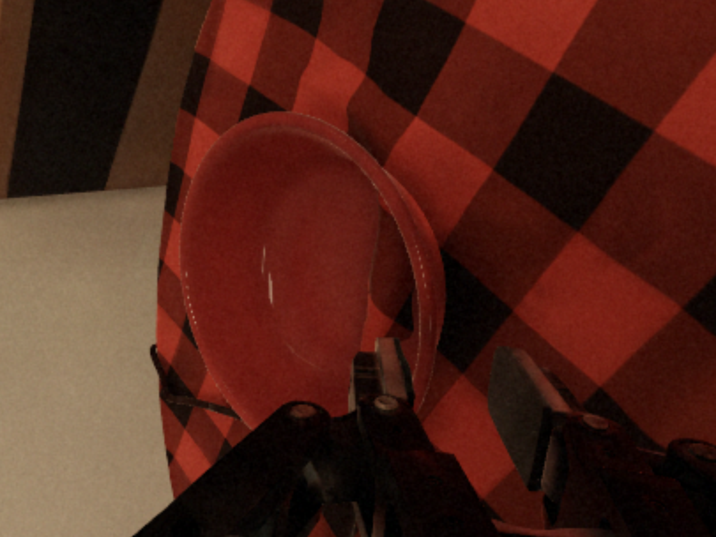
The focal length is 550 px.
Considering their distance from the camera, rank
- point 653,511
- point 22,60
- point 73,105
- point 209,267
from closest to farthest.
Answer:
point 653,511, point 209,267, point 22,60, point 73,105

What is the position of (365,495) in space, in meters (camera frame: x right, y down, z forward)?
(0.000, 0.049, 0.120)

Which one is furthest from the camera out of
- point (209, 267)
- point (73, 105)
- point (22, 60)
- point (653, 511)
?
point (73, 105)

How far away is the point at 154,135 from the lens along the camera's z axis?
2.617ft

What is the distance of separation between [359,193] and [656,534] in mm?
200

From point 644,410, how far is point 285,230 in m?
0.18

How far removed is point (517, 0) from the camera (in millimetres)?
216

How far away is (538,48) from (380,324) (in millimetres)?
129

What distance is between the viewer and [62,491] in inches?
21.39

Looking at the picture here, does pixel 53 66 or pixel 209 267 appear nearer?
pixel 209 267

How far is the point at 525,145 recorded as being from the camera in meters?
0.22

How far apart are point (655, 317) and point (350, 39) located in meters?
0.17

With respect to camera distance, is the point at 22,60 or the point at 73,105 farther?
the point at 73,105

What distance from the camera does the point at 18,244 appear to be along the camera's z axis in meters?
0.69

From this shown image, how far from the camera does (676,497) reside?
9.8 centimetres

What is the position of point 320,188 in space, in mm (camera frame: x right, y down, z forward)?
(-22, -42, 283)

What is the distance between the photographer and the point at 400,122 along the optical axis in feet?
0.80

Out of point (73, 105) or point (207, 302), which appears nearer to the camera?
point (207, 302)

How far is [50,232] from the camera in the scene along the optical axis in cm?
73.0

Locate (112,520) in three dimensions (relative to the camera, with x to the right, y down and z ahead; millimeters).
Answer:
(-272, 277, 557)

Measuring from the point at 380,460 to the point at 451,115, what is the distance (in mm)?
168

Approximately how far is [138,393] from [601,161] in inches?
24.31

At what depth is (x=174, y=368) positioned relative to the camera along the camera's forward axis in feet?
1.40
